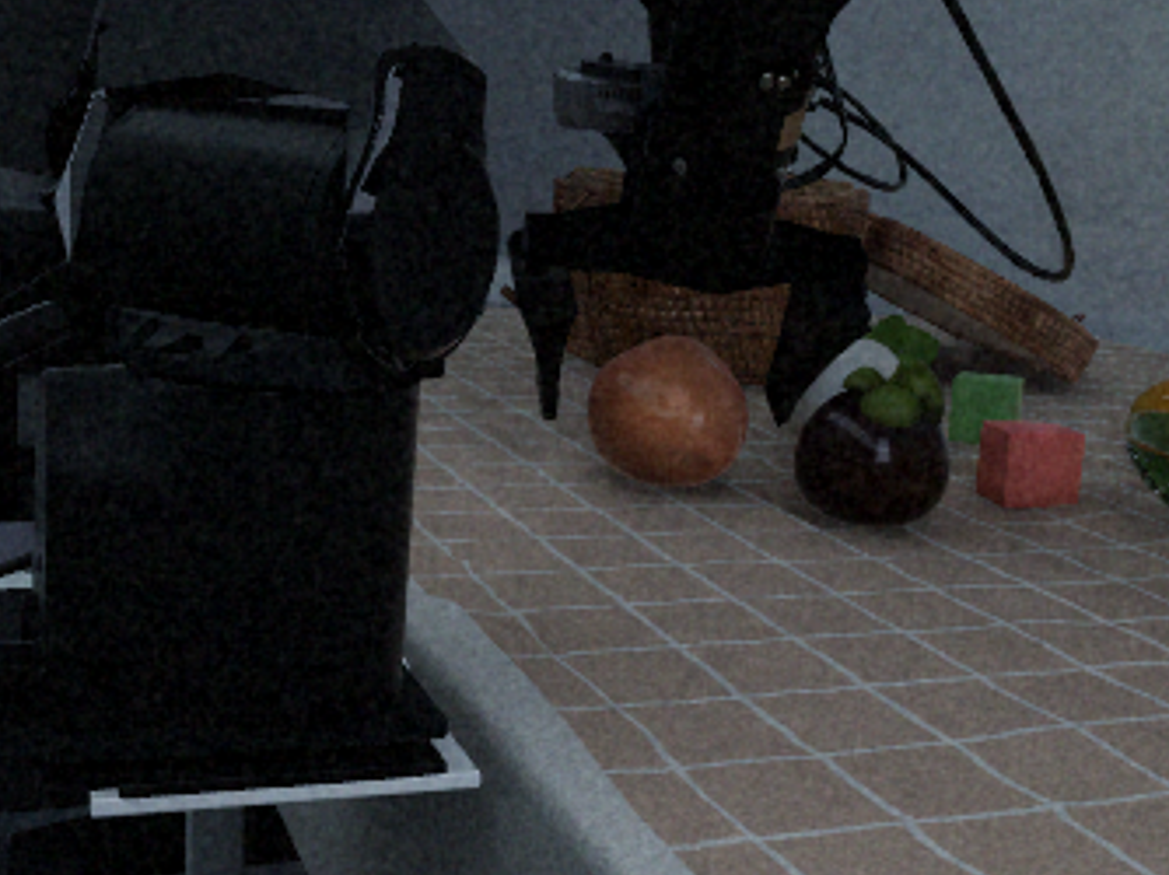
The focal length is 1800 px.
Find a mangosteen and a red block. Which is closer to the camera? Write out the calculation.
Mangosteen: at (897, 446), depth ≈ 70.3 cm
Red block: at (1037, 481), depth ≈ 78.9 cm
Depths: 70.3 < 78.9
Answer: mangosteen
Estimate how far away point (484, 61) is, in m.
2.108
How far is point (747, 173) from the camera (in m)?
0.691
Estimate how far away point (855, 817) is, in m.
0.417
